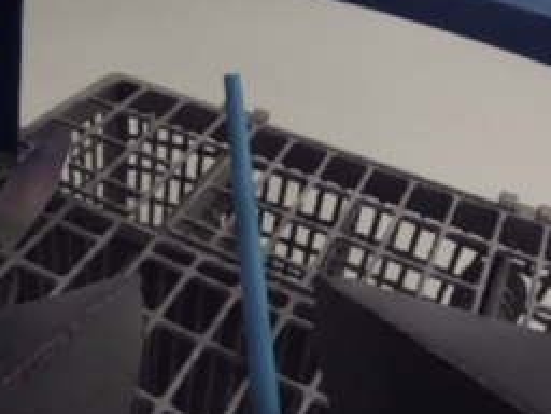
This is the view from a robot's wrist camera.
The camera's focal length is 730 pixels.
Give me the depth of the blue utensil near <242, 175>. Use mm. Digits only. 161
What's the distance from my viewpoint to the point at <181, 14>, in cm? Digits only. 59.5
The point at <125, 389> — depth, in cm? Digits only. 9.9
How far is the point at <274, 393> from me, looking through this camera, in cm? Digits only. 18.2
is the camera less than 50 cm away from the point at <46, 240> Yes.
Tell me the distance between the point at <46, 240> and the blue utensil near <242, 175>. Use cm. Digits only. 10.7
